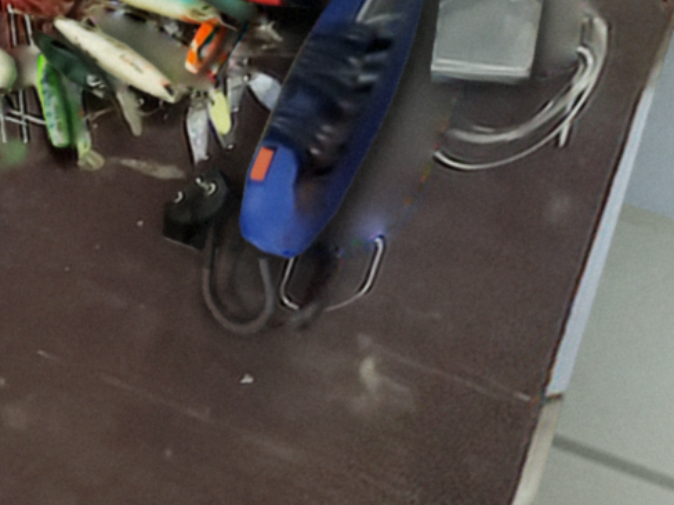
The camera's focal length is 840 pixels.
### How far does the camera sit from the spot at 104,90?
22 in

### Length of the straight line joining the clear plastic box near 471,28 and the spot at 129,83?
9 in

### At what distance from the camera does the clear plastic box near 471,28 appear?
20 in

